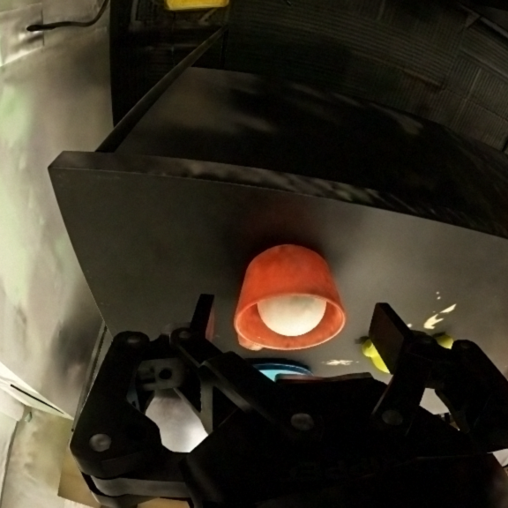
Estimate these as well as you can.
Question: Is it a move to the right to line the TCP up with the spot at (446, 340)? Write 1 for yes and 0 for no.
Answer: 1

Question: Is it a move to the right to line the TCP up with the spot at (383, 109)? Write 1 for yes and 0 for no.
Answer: 1

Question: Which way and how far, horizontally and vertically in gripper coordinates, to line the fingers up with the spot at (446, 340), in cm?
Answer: Move the gripper 16.0 cm to the right and 7.4 cm down.

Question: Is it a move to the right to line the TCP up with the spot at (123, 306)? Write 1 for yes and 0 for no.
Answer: 0

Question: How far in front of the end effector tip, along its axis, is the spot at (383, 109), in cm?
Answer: About 18.5 cm along the axis.

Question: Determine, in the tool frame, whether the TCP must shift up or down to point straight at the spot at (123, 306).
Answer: Shift down.

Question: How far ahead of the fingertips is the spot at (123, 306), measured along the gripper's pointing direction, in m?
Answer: Still 0.053 m.

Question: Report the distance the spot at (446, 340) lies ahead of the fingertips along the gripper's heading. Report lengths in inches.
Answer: Approx. 2.1 in.

